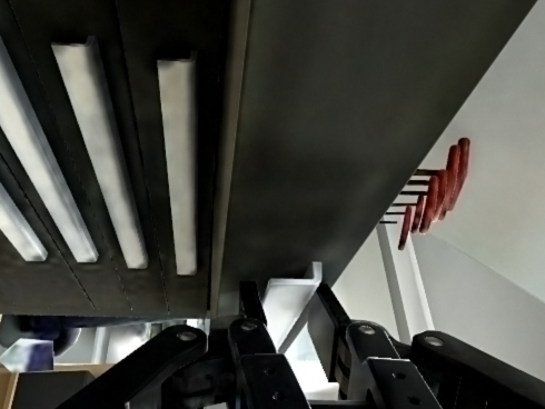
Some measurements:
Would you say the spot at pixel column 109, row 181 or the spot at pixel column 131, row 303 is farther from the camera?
The spot at pixel column 131, row 303
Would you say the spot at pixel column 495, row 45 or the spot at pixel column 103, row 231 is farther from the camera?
The spot at pixel column 103, row 231
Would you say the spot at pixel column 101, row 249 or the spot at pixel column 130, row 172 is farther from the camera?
The spot at pixel column 101, row 249
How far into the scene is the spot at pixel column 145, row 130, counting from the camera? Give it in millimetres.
Roughly 257 mm
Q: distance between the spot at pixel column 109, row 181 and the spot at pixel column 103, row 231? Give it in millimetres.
Roughly 93 mm
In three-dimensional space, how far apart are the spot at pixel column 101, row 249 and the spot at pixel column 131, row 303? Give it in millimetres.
Roughly 143 mm
